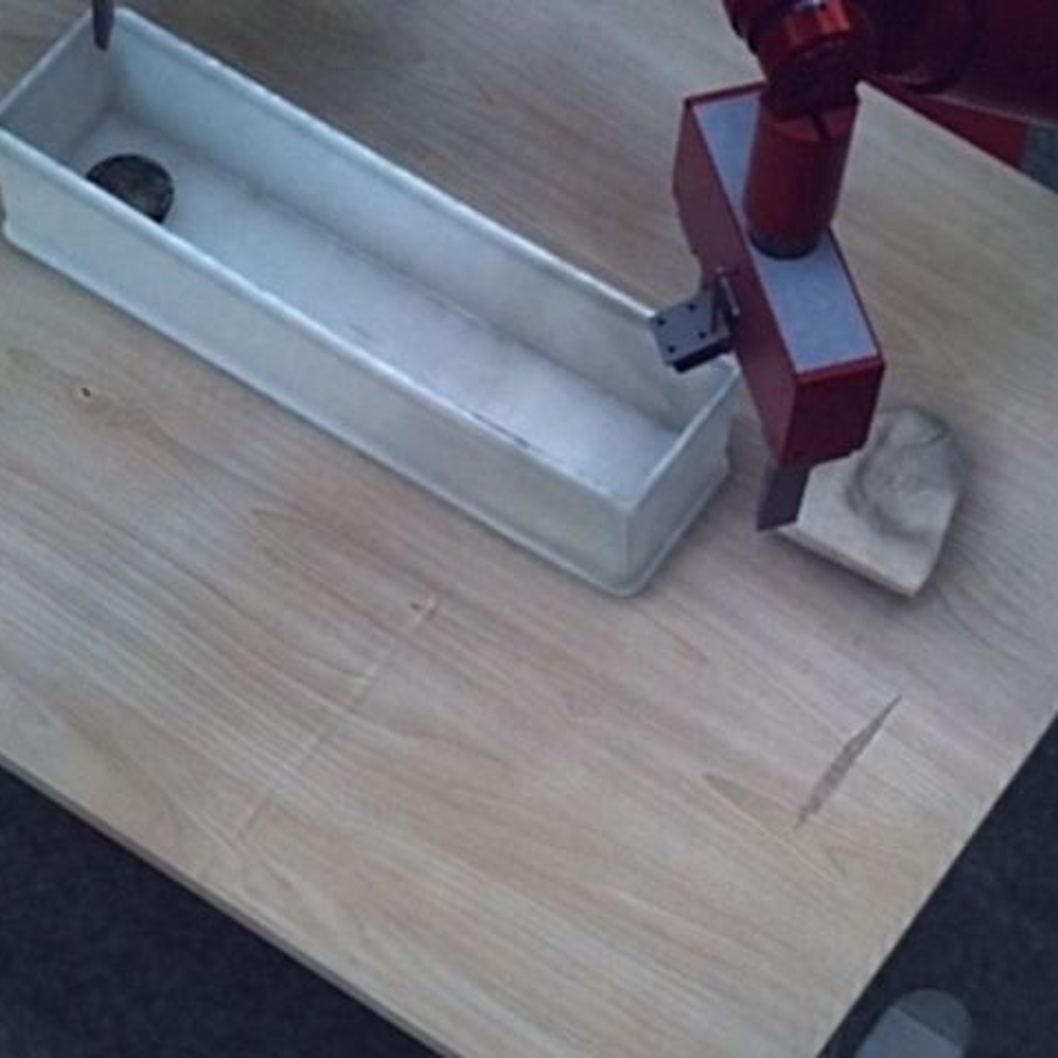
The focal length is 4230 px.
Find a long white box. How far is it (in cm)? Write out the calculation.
Location: (543, 360)
Opposite edges: (7, 94), (709, 497)
Size in the image = sqrt((709 - 7)^2 + (497 - 94)^2) = 809 px
Real size: about 42.4 cm
Depth = focal length * real size / size in the image = 4230 * 42.4 / 809 = 221.7 cm
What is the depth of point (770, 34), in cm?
179.7
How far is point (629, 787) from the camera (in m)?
2.120
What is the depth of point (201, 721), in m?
2.128
